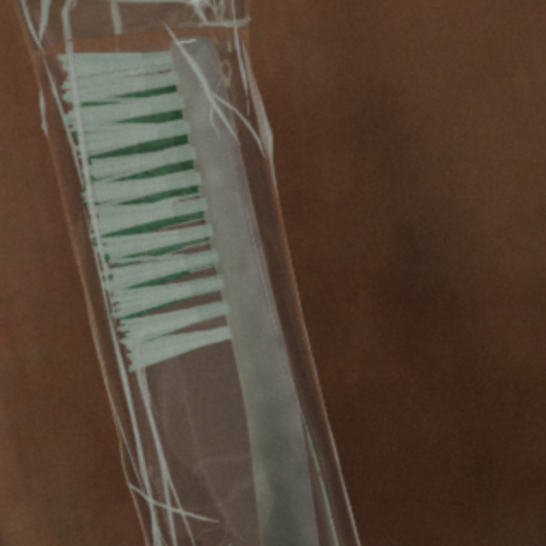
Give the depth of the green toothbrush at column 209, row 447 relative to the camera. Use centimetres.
9.4
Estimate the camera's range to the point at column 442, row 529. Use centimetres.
14.1
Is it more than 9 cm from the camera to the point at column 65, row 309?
Yes.
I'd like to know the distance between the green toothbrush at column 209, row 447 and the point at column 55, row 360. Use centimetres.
4.9
